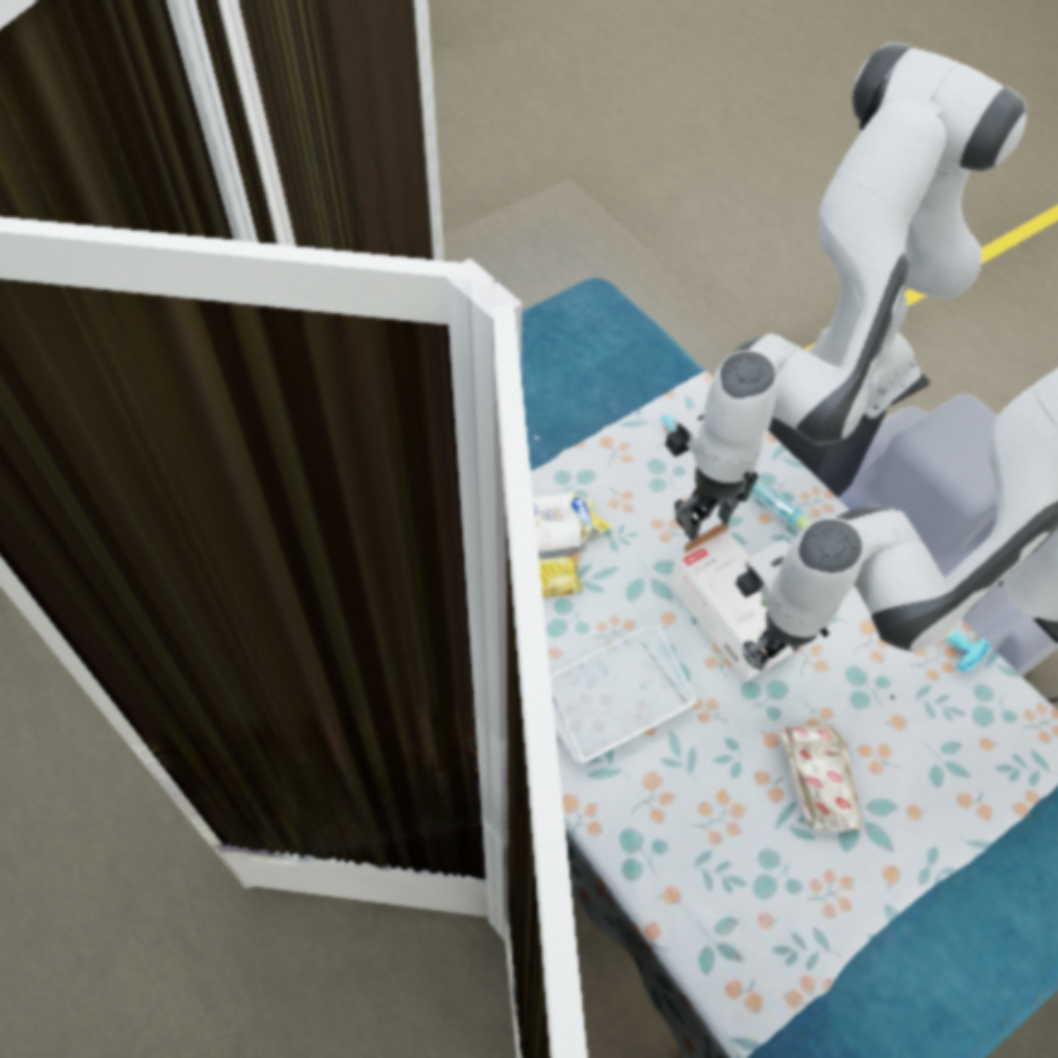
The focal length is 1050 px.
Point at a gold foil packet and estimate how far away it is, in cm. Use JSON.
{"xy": [824, 758], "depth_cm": 151.4}
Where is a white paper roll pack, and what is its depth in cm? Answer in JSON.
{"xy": [576, 515], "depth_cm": 171.2}
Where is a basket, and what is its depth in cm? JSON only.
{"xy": [627, 675], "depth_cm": 161.1}
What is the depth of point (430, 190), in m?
2.380
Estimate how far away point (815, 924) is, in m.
1.419
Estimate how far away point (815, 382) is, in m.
1.359
